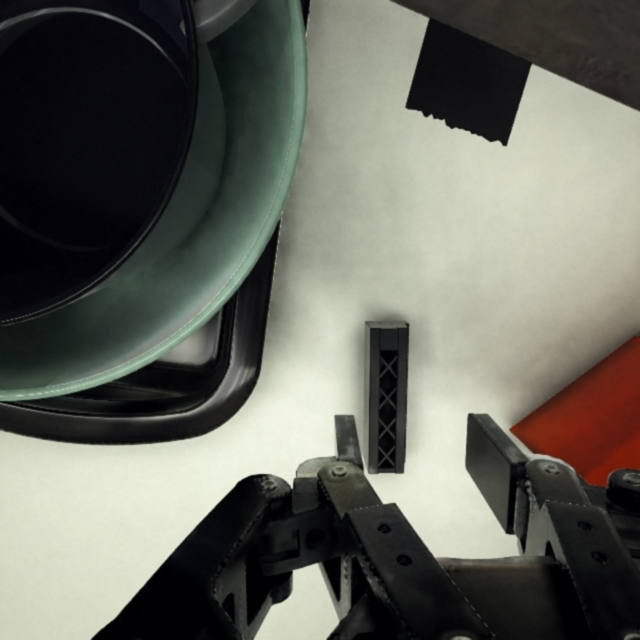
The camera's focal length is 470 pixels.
Q1. Estimate the gripper-frame move that brings the fingertips to the spot at 60,490. Answer in centimeters. Round it. Spell it out.
A1. left fifteen centimetres, down five centimetres, forward five centimetres

Q2. How distant is the spot at 507,540 from the gripper fingertips (centimeters)? Round it. Spell it out.
A2. eleven centimetres

Q3. Give me the side offset to the spot at 433,169, measured from the fingertips. Answer in centimeters. Round it. Spell it out.
A3. right two centimetres

Q4. If we only count the gripper's forward direction, how far is the spot at 433,169 from the fingertips (centimeters)? Round it. Spell it out.
A4. five centimetres

